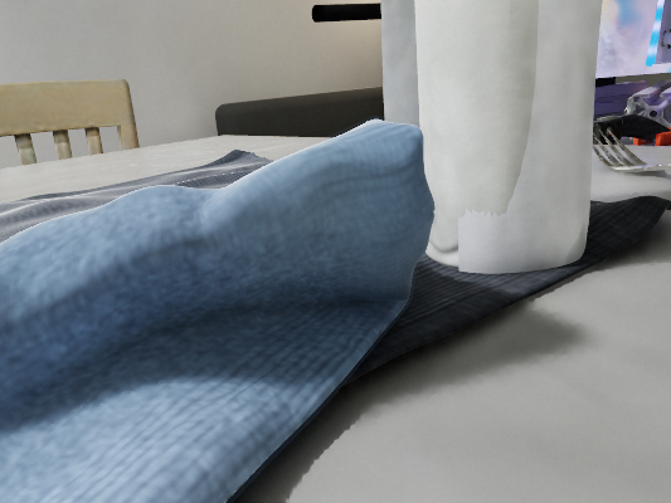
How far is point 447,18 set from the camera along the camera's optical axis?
16.6cm

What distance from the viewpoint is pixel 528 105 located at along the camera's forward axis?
6.61 inches

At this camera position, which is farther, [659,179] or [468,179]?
[659,179]

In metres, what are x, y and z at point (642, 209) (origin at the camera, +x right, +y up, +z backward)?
(0.128, 0.018, -0.220)

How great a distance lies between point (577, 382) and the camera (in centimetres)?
12.5

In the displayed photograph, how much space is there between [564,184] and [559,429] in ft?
0.320

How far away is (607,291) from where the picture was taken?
0.565ft

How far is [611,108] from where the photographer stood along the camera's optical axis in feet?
2.524

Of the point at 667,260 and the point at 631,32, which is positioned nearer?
the point at 667,260

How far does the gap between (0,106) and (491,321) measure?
1036 mm

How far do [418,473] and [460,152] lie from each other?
0.368 ft

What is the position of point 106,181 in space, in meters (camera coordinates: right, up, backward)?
(-0.246, 0.075, -0.537)

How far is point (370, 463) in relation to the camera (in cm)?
10.3

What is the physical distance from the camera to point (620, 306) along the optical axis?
0.528 feet

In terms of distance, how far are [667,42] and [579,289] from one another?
23.25 inches

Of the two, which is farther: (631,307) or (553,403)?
(631,307)

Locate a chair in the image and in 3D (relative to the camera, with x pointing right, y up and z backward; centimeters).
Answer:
[10,101], at (-59.9, 27.7, -91.5)

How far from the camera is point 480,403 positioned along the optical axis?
0.120 metres
